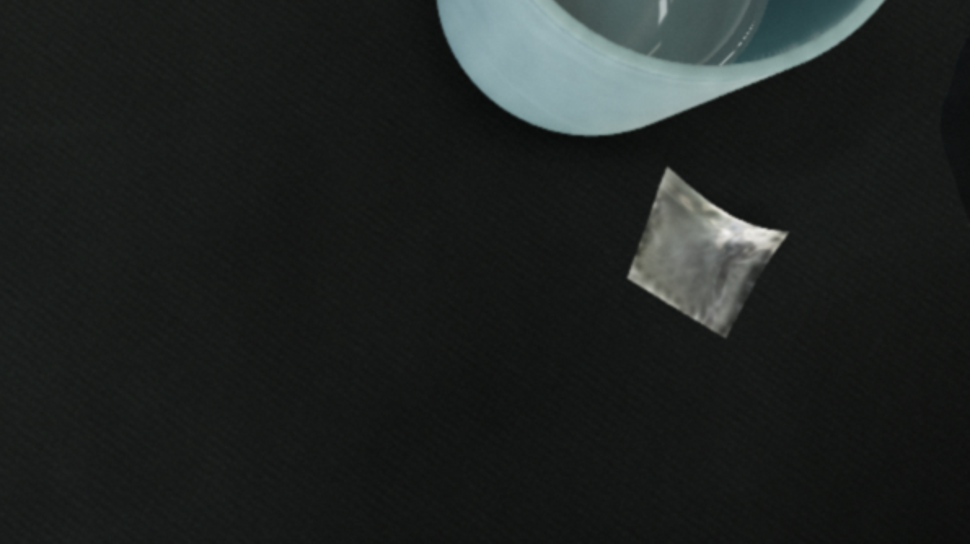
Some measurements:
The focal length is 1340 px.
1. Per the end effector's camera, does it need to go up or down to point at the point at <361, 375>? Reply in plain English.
Down.
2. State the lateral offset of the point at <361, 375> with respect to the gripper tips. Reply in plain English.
Looks like 0.005m to the left.
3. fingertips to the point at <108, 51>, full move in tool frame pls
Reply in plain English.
Go 0.063m to the left, 0.093m down and 0.168m forward.
